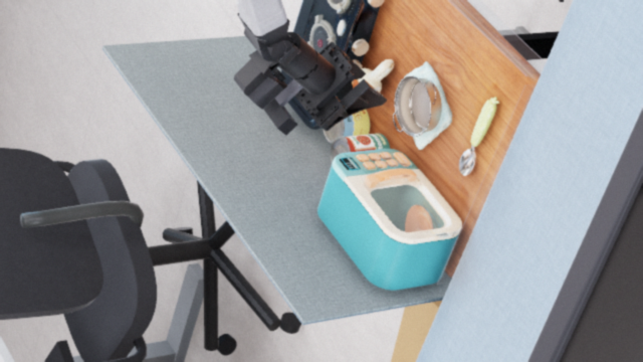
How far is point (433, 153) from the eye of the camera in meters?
2.846

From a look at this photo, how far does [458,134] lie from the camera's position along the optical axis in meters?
2.784

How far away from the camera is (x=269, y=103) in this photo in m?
2.691

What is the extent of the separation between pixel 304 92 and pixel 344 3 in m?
0.252

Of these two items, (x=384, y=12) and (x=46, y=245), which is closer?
(x=384, y=12)

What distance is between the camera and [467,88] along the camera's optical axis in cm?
275.2

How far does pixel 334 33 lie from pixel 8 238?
1411 mm

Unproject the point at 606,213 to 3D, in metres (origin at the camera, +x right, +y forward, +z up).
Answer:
(0.271, 1.646, -0.031)

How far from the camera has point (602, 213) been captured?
165.0 centimetres

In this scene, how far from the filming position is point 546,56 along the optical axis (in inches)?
136.45

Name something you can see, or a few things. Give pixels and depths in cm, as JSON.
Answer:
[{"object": "silver pot", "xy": [409, 95], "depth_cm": 286.4}, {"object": "green-handled utensil", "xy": [479, 128], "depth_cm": 271.3}, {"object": "blue cloth", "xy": [419, 141], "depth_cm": 286.4}]

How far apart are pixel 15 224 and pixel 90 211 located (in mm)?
184

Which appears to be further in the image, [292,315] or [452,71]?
[292,315]

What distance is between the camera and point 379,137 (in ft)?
9.670

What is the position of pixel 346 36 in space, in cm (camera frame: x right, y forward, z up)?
(4.2, 294.2, 24.5)

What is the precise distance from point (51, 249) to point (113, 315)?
310mm

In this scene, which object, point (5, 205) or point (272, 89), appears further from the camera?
point (5, 205)

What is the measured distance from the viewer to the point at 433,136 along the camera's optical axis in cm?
283.0
